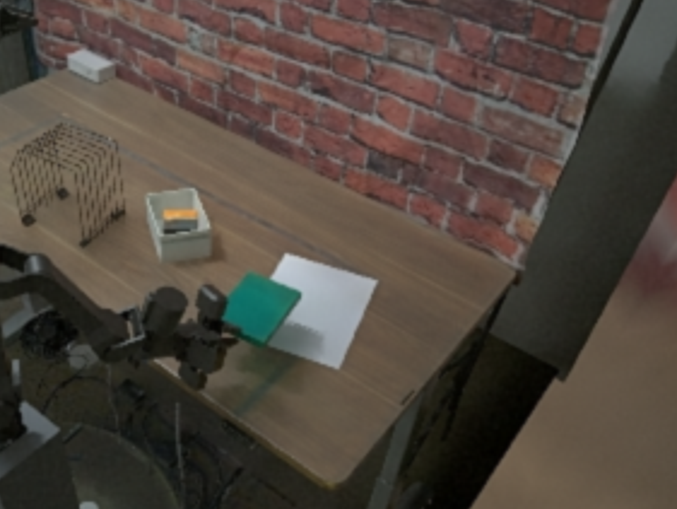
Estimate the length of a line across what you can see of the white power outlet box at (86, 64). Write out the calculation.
True size: about 15.0 cm
Edges: (69, 55), (112, 77)
Size in the image = sqrt((112 - 69)^2 + (77 - 55)^2) = 48 px
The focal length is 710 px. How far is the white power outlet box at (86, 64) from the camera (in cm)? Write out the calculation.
Distance from the camera = focal length * true size / size in the image = 710 * 15.0 / 48 = 221.9 cm
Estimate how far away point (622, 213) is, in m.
2.12
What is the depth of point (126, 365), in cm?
249.2
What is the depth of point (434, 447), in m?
2.31
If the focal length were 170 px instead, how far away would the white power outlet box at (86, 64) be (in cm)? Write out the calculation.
Distance from the camera = focal length * true size / size in the image = 170 * 15.0 / 48 = 53.1 cm
